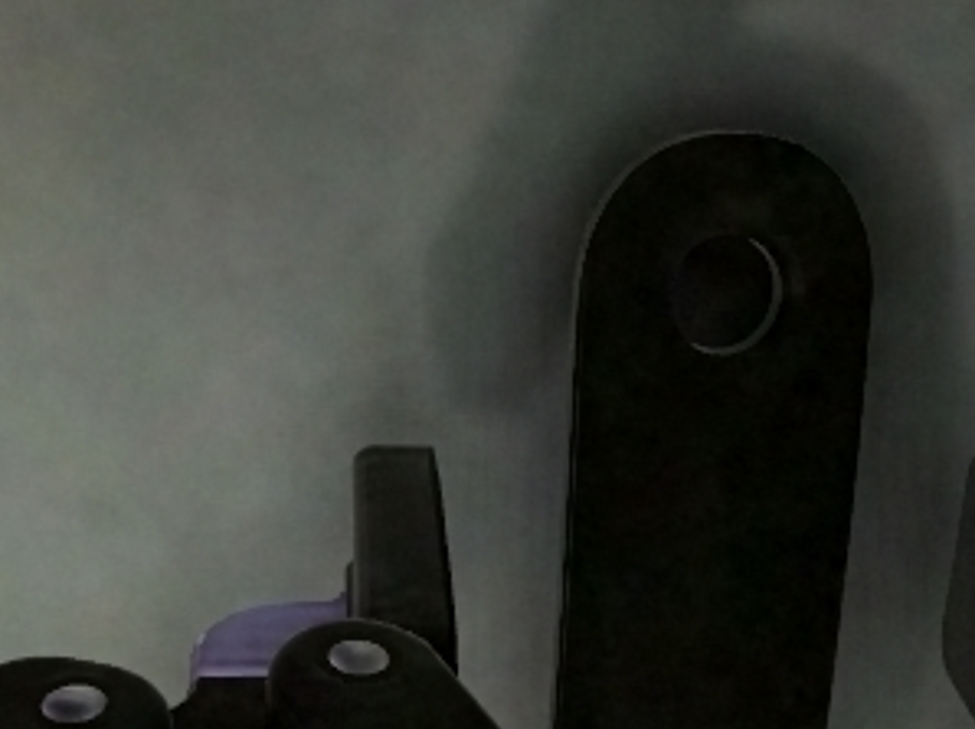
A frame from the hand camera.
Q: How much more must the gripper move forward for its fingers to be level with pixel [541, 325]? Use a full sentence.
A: In the gripper's forward direction, the gap from the tips to pixel [541, 325] measures 0.006 m.
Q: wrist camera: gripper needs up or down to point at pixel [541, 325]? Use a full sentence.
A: For the fingers to point right at pixel [541, 325], the wrist-cam view says move up.
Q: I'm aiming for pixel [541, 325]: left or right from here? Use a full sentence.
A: With respect to the fingers, pixel [541, 325] is located on the left.
